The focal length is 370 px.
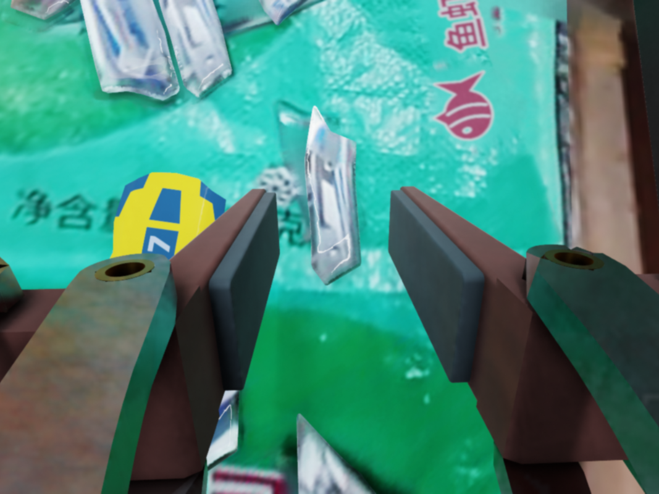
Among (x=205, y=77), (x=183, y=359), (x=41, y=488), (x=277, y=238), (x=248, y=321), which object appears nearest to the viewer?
(x=41, y=488)

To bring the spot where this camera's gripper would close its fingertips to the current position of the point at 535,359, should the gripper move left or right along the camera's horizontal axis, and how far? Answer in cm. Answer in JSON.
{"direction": "right", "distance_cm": 2.2}

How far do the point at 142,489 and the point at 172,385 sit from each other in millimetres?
16

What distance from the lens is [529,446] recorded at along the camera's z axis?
0.047 metres

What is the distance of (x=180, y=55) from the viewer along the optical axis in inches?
6.07

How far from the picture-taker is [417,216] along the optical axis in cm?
8.2

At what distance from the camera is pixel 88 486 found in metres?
0.018

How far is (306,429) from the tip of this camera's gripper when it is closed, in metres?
0.072

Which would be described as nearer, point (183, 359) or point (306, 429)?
point (183, 359)

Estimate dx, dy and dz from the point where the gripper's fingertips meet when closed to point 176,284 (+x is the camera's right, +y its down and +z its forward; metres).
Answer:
(-0.022, 0.012, -0.061)

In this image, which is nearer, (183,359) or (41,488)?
(41,488)

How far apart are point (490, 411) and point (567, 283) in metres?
0.024

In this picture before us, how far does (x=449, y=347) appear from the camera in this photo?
0.060m

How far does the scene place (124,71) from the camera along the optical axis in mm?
151

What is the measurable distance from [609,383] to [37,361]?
0.134 feet

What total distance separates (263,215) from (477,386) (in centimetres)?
5.5

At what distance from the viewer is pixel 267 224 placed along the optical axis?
8.9 cm

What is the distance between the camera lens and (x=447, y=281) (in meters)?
0.060

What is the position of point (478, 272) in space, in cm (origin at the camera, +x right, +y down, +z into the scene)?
(2.2, 0.4, 5.4)

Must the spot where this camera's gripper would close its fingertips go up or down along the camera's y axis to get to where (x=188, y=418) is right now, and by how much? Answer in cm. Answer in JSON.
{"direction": "down", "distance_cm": 2.7}

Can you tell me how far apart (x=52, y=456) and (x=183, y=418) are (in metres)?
0.027

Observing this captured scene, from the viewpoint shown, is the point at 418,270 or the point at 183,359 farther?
the point at 418,270

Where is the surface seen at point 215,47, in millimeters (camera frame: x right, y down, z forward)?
(-47, -83, 155)

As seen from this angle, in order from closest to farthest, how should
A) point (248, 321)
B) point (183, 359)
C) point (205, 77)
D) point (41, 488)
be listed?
point (41, 488) → point (183, 359) → point (248, 321) → point (205, 77)

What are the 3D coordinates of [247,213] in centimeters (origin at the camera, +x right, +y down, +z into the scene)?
(-1.8, -0.8, 8.3)

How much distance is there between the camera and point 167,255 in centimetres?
14.0

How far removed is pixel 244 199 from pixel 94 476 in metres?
0.080
